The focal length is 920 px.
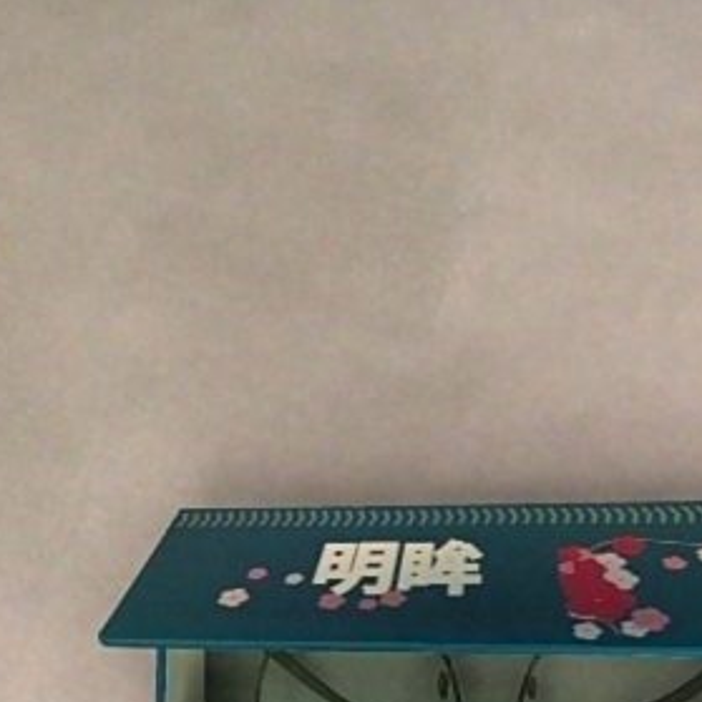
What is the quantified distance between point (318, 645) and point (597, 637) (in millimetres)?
54

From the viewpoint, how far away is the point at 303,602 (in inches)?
7.60

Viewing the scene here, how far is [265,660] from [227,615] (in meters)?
0.055

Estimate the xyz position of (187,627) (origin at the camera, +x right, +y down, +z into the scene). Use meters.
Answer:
(-0.034, 0.058, 0.188)

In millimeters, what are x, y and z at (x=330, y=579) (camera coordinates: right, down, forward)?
(-4, 51, 200)

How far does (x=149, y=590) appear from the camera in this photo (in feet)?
0.668

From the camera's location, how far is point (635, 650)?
169mm

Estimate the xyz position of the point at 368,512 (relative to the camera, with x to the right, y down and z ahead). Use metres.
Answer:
(0.004, 0.041, 0.228)

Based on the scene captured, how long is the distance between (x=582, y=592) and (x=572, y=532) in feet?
0.080

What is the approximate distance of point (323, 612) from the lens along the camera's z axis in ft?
0.619

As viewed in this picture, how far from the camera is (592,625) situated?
17.6 centimetres

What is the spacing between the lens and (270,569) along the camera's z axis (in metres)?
0.207

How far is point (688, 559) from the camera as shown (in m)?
0.194

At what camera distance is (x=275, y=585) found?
0.658 feet

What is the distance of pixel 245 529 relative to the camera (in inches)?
8.89
